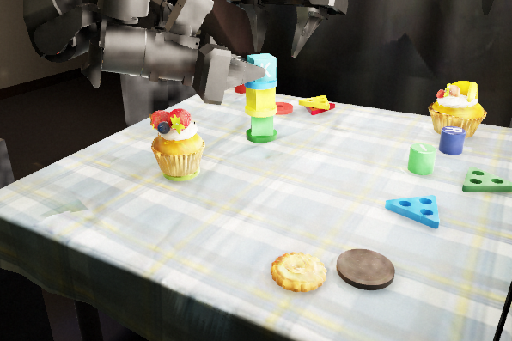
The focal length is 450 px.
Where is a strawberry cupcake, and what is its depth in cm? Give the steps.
Location: (179, 130)
Edge pixels: (175, 109), (180, 176)
Span in pixels = √((180 - 175)² + (176 - 109)²) = 67 px
True span ≈ 7.7 cm
Depth = focal length × true span / span in pixels = 450 × 7.7 / 67 = 51.7 cm
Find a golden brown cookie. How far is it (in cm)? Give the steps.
Location: (312, 272)
Edge pixels: (270, 271), (326, 271)
Span in pixels = 326 - 270 = 56 px
True span ≈ 4.4 cm
Depth = focal length × true span / span in pixels = 450 × 4.4 / 56 = 35.4 cm
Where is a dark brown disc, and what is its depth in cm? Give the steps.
Location: (362, 275)
Edge pixels: (336, 265), (395, 273)
Span in pixels = √((395 - 336)² + (273 - 265)²) = 60 px
True span ≈ 4.5 cm
Depth = focal length × true span / span in pixels = 450 × 4.5 / 60 = 33.8 cm
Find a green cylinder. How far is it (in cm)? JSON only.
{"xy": [419, 153], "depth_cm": 50.1}
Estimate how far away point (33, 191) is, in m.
0.504
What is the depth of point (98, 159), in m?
0.578
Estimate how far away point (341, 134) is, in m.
0.629
